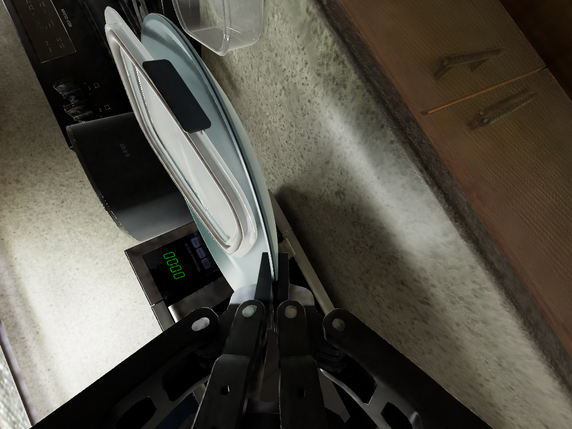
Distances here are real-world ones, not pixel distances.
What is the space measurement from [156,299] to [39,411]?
1.663 feet

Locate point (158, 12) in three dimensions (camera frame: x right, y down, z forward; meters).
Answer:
(-0.265, -0.420, 0.429)

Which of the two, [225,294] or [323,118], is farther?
[225,294]

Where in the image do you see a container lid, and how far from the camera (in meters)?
(152, 86), 0.124 meters

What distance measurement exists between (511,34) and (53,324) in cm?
132.9

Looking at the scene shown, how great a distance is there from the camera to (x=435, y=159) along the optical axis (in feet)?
0.630

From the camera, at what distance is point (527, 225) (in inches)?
11.27

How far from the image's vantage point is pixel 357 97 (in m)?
0.210

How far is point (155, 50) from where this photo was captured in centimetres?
14.1

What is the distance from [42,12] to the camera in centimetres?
58.3

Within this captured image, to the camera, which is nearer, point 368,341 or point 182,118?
point 368,341

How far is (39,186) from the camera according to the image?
57.4cm

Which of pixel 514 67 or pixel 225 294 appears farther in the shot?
pixel 514 67

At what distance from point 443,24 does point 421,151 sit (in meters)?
0.388

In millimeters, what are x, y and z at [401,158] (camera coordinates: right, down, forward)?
(111, -54, 199)

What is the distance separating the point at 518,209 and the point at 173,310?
493 mm

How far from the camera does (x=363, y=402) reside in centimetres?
7.6

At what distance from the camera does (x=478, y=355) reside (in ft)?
0.714
